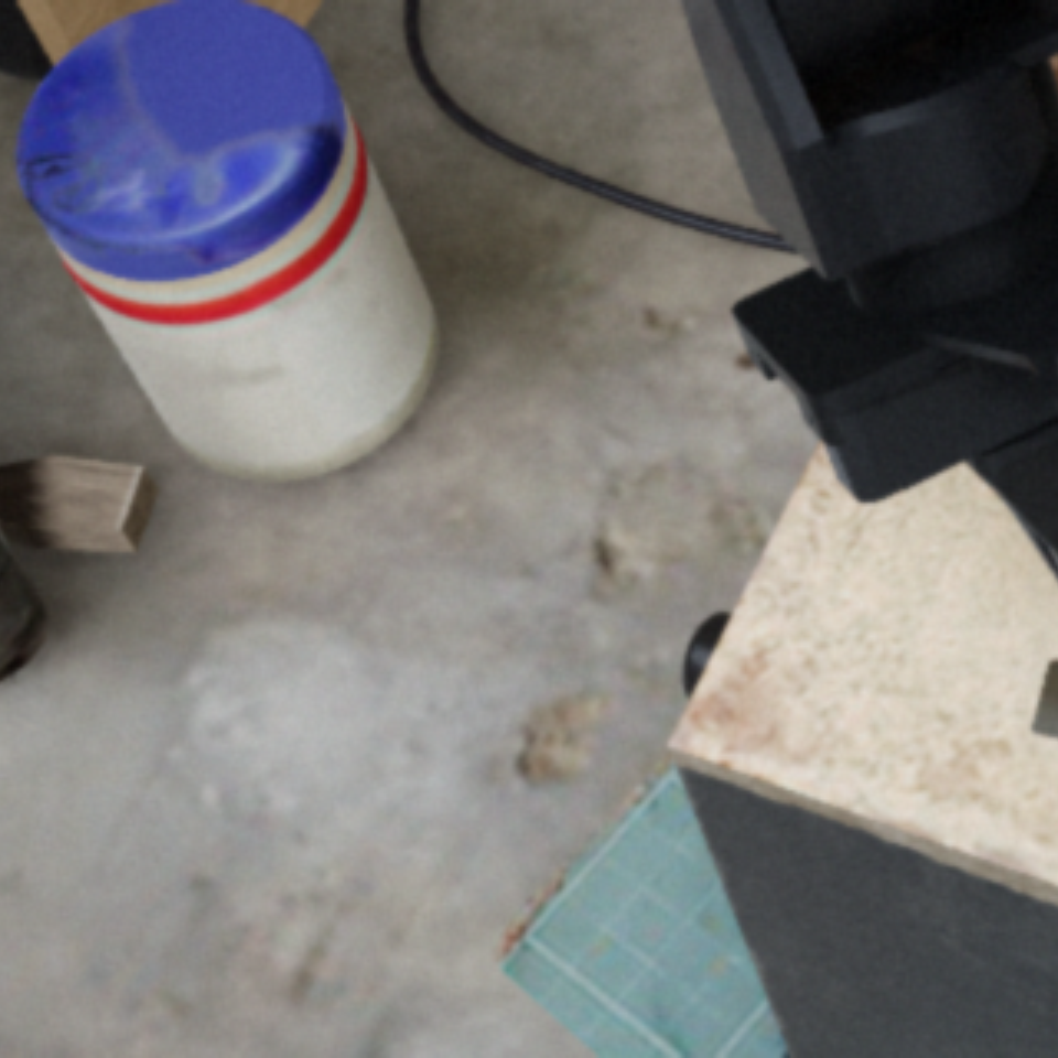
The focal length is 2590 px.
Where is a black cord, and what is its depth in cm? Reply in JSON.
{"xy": [603, 186], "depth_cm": 115.7}
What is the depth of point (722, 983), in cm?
95.3
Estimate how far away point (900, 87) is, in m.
0.529
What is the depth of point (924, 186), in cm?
52.5
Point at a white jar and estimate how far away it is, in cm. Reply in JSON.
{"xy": [226, 355], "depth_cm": 101.7}
